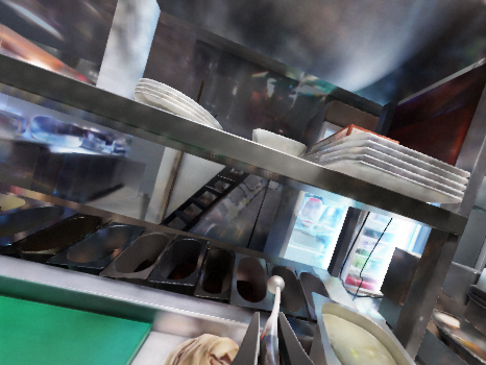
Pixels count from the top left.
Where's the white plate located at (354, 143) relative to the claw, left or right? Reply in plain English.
With respect to the fingers, the white plate located at (354, 143) is located on the right.
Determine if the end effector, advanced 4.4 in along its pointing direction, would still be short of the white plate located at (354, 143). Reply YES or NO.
YES
